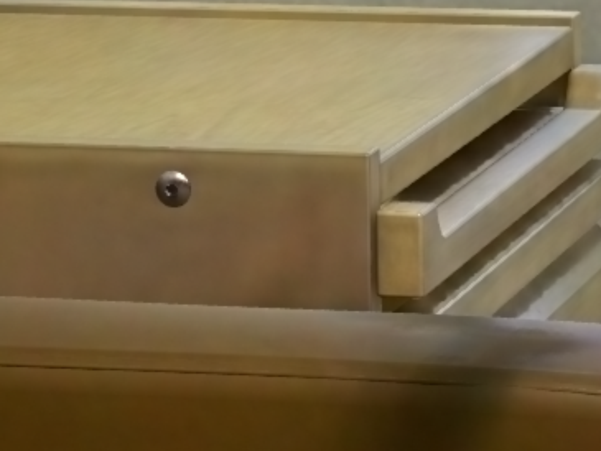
From the lens, the point at <2, 53> is about 2.16 m away.
Judging by eye, the point at <139, 198> is 1.88 m from the camera.
As the crow flies, the point at <191, 269> to the point at <139, 198> is 0.04 m.
